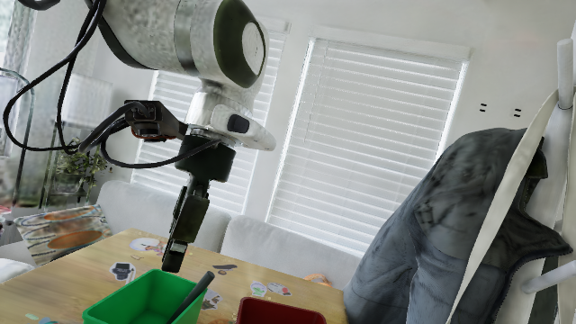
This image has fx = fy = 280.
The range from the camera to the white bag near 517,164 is 451 mm.
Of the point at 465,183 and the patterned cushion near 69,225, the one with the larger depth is the patterned cushion near 69,225.
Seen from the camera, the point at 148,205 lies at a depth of 1714 mm.
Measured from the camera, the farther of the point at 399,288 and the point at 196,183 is the point at 399,288.
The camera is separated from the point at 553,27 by 1399 mm.
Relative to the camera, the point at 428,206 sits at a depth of 548 mm.
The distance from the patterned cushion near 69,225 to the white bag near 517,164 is 1904 mm.
